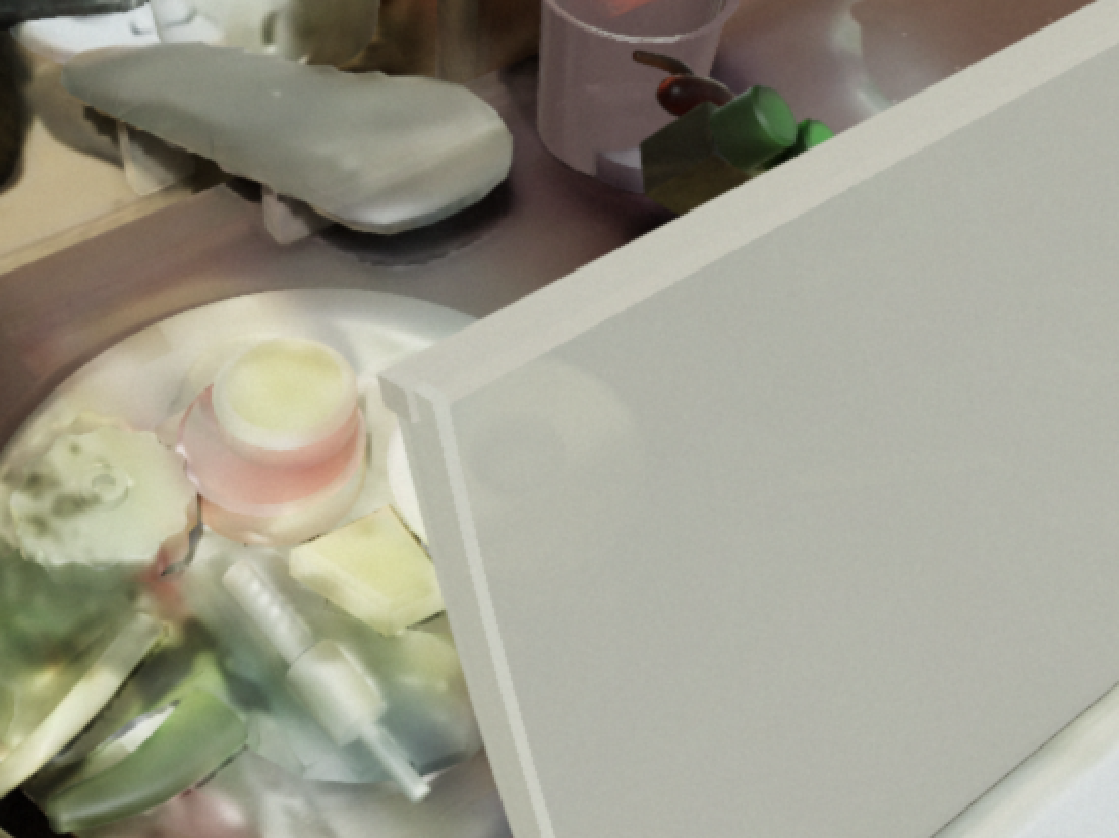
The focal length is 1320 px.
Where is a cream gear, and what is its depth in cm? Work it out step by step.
Location: (125, 529)
Opposite edges: (10, 507), (197, 507)
Span in pixels = 197 - 10 = 187 px
Physical span ≈ 4.5 cm
Depth = focal length × physical span / span in pixels = 1320 × 4.5 / 187 = 31.8 cm
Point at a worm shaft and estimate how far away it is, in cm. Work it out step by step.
Location: (316, 686)
Opposite edges: (230, 569), (423, 797)
Span in pixels = √((423 - 230)² + (797 - 569)²) = 299 px
Physical span ≈ 6.9 cm
Depth = focal length × physical span / span in pixels = 1320 × 6.9 / 299 = 30.5 cm
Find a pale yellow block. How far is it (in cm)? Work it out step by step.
Location: (393, 599)
Opposite edges: (341, 525), (392, 633)
Span in pixels = √((392 - 341)² + (633 - 525)²) = 119 px
Physical span ≈ 2.9 cm
Depth = focal length × physical span / span in pixels = 1320 × 2.9 / 119 = 32.2 cm
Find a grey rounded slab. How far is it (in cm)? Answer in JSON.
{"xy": [283, 139], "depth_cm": 39.9}
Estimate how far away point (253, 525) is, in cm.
33.5
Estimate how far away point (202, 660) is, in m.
0.307
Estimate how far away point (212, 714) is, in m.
0.295
